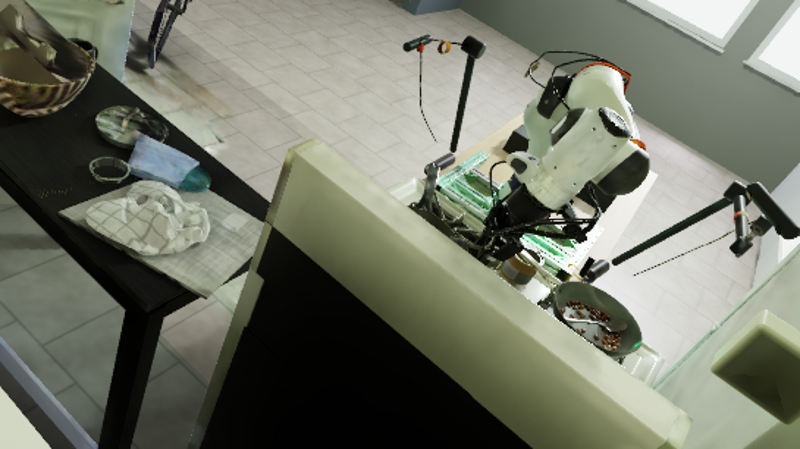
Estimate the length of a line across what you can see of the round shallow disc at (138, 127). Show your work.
Actual span ≈ 18.3 cm
Opposite edges: (97, 127), (165, 127)
Span in pixels = 165 - 97 = 68 px
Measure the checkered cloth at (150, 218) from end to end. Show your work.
Actual span ≈ 21.4 cm
Opposite edges: (113, 199), (198, 242)
Span in pixels = sqrt((198 - 113)^2 + (242 - 199)^2) = 95 px
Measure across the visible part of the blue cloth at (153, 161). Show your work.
Actual span ≈ 14.9 cm
Opposite edges: (132, 151), (184, 176)
Span in pixels = sqrt((184 - 132)^2 + (176 - 151)^2) = 58 px
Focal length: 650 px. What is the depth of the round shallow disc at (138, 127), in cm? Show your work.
Distance = focal length * actual span / span in pixels = 650 * 18.3 / 68 = 174.9 cm
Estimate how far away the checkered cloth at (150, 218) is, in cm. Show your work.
Distance = focal length * actual span / span in pixels = 650 * 21.4 / 95 = 146.4 cm
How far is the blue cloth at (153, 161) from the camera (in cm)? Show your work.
Distance = focal length * actual span / span in pixels = 650 * 14.9 / 58 = 167.0 cm
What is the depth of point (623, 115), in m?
1.293
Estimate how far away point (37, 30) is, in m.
1.715
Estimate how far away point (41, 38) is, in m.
1.689
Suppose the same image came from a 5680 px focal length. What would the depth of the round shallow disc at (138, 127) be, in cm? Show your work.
Distance = focal length * actual span / span in pixels = 5680 * 18.3 / 68 = 1528.6 cm
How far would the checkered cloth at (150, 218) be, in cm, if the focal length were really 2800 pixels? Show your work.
Distance = focal length * actual span / span in pixels = 2800 * 21.4 / 95 = 630.7 cm
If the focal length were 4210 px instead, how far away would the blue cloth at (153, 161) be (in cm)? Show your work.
Distance = focal length * actual span / span in pixels = 4210 * 14.9 / 58 = 1081.5 cm
